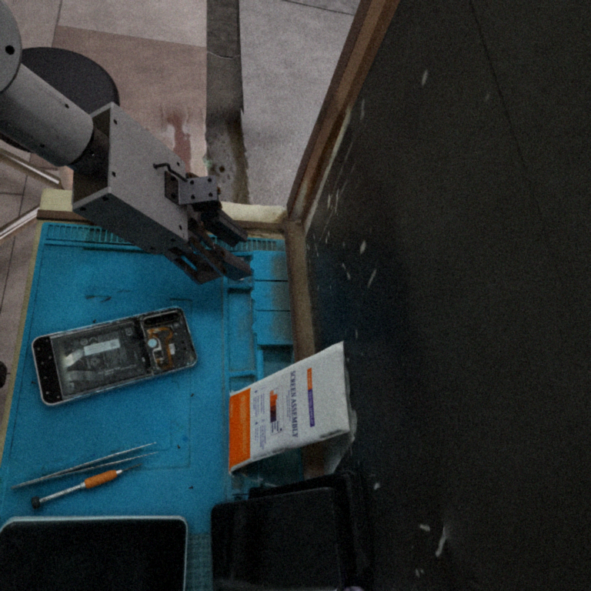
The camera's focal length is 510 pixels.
Determine whether the orange handled screwdriver @ column 35, row 502 is positioned farther from the camera than the phone board cover @ column 180, row 346.
=> No.
In this picture, how far from the camera is the white packet @ column 278, row 413 (centimeters)?
=> 47.7 cm.
Give me the range from the camera to point column 191, row 42. Measure in centimeters.
=> 204.7 cm.
Of point column 131, row 287 and point column 147, row 170, which has the smaller depth?
=> Point column 147, row 170.
If I'm looking through this camera, how far away is the opened phone @ column 59, row 355 (centimeters)?
=> 52.8 cm.
Determine whether point column 222, row 432 is positioned at a distance of less than 80 cm from the camera.
=> Yes.
How far is the phone board cover @ column 180, row 346 located from the orange handled screwdriver @ column 35, row 502 (centimeters)?
=> 19.6 cm.
I want the one farther from the camera, point column 8, row 540 or point column 105, row 283.
=> Point column 105, row 283.
